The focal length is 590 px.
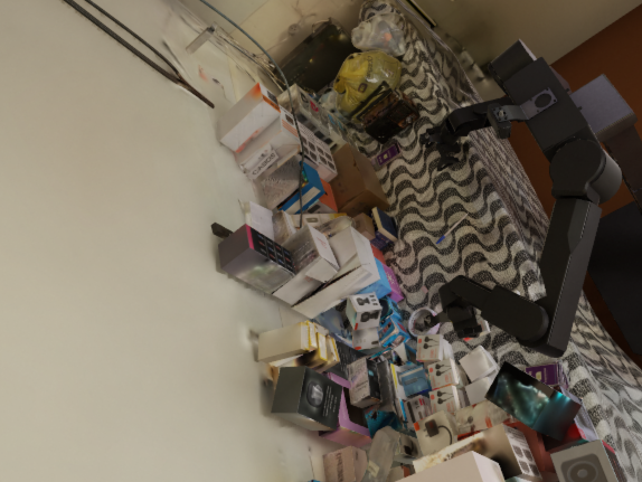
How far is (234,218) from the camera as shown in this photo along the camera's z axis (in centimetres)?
192.1

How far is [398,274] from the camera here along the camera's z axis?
6.706 feet

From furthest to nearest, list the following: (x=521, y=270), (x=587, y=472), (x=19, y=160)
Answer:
(x=521, y=270)
(x=19, y=160)
(x=587, y=472)

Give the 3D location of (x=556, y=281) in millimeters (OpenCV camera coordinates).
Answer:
(494, 84, 1233)

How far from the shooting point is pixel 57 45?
64.72 inches

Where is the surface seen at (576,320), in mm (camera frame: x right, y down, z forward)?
(929, 288, 2135)

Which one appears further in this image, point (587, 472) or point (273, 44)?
point (273, 44)

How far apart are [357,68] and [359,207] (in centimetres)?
56.0

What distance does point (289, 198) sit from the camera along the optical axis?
202.3cm

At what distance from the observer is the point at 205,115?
84.17 inches

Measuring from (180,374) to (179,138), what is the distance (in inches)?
33.75

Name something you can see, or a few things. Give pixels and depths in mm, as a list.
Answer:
- translucent plastic bag (393,29): 2346 mm
- dark grey box (310,403): 1494 mm

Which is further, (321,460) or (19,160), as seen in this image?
(321,460)

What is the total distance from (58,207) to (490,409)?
1.17 m

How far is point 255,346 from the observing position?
64.97 inches

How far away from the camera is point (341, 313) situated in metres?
2.13

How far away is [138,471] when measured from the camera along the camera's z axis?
44.76 inches

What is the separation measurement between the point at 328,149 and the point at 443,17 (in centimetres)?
103.4
